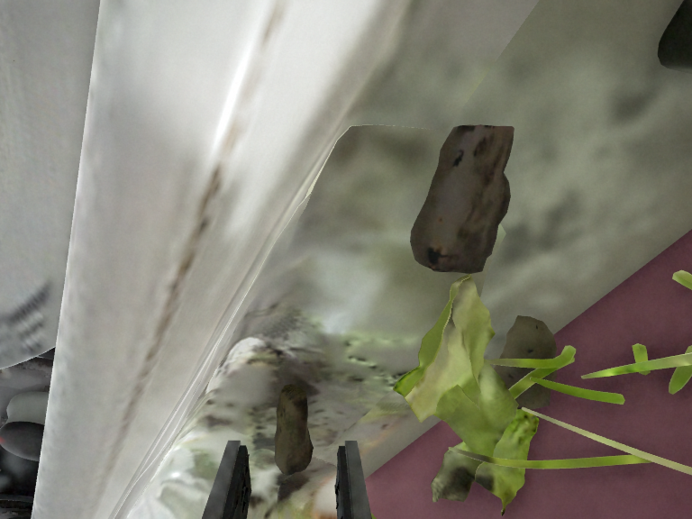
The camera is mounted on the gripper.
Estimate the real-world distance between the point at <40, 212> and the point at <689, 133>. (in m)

approximately 0.187 meters

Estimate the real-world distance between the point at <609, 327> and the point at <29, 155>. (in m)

approximately 0.195 meters

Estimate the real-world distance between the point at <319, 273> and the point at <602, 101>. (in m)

approximately 0.097 meters

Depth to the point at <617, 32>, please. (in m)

approximately 0.085 meters

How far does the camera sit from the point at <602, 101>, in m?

approximately 0.093 meters

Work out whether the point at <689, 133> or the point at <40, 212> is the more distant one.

the point at <689, 133>

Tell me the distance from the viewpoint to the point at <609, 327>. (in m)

approximately 0.127 meters

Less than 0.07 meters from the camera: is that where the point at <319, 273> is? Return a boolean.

false

